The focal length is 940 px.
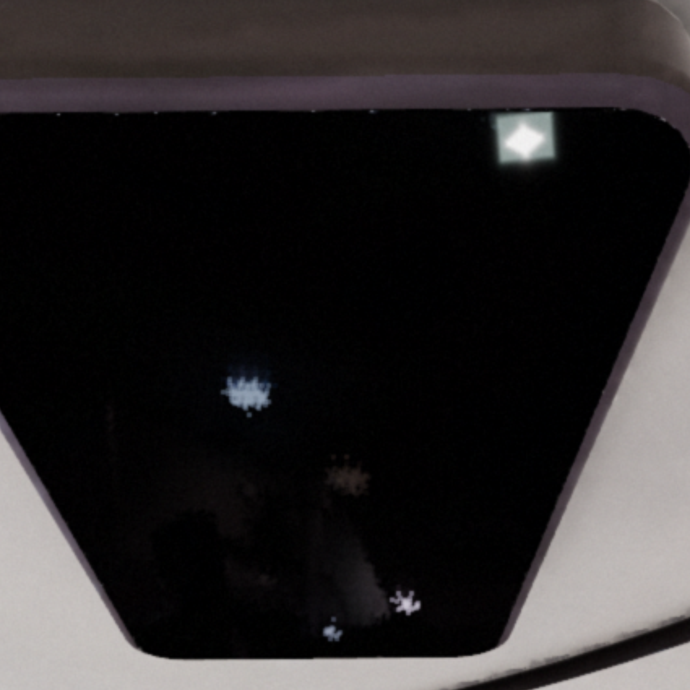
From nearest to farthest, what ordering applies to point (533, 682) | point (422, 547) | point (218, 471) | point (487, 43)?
point (487, 43)
point (218, 471)
point (422, 547)
point (533, 682)

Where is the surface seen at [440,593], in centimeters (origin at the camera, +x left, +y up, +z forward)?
(-1.7, -4.4, 16.7)

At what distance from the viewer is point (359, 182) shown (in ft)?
0.27

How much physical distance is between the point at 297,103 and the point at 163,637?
0.449ft

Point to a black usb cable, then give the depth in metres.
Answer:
[512,682], 0.253 metres

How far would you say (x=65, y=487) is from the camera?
13.2 cm

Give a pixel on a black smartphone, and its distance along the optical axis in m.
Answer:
(278, 424), 0.118 m

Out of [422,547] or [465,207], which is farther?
[422,547]

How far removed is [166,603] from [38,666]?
0.334 feet

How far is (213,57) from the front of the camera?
7.6cm

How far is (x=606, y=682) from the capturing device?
0.875 ft

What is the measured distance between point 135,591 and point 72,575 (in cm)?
3.9

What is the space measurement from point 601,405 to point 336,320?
3.7cm

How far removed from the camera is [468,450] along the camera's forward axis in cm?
12.4

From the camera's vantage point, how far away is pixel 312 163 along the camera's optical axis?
0.08m

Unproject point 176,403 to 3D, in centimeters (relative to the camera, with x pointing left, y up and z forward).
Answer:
(2.0, -0.7, 11.4)

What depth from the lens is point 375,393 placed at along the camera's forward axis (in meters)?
0.11

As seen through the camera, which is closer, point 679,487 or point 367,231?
point 367,231

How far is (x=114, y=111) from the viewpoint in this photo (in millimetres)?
77
